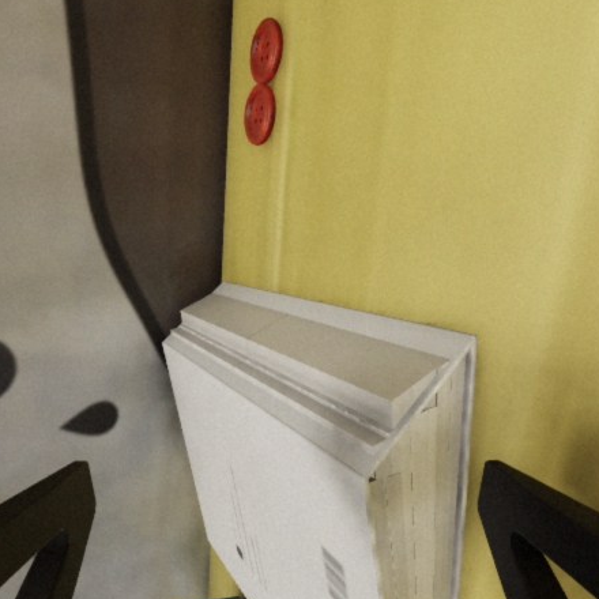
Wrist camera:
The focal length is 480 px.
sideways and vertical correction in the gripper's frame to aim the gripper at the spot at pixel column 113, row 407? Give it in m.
In the gripper's own frame, pointing the fingers straight at the spot at pixel column 113, row 407 calls for a shift of 0.10 meters to the left and 0.09 meters down.
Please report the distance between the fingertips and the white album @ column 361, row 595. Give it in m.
Estimated at 0.06 meters.
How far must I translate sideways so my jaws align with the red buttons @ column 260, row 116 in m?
0.01 meters to the left to line up with the red buttons @ column 260, row 116.
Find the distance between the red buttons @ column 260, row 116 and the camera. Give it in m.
0.24 meters.
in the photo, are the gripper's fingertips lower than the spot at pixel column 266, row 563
No.
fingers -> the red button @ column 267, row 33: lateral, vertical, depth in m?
Looks like 0.01 meters to the left, 0.11 meters up and 0.17 meters forward.
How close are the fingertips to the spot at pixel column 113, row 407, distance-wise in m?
Around 0.20 meters to the spot at pixel column 113, row 407.
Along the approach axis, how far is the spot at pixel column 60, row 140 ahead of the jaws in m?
About 0.16 meters, forward only.
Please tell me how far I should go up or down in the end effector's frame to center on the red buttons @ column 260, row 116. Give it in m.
Nudge it 0.08 meters up.
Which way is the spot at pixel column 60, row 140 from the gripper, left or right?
It's left for the spot at pixel column 60, row 140.
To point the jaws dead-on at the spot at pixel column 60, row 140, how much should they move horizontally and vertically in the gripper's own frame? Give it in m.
To line the gripper up with the spot at pixel column 60, row 140 in its own frame, it should move 0.11 meters to the left and 0.07 meters up.
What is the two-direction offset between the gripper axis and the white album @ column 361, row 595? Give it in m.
The alignment correction needed for the white album @ column 361, row 595 in the gripper's own frame is 0.02 meters to the right and 0.05 meters down.
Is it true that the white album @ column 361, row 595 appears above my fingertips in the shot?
No.
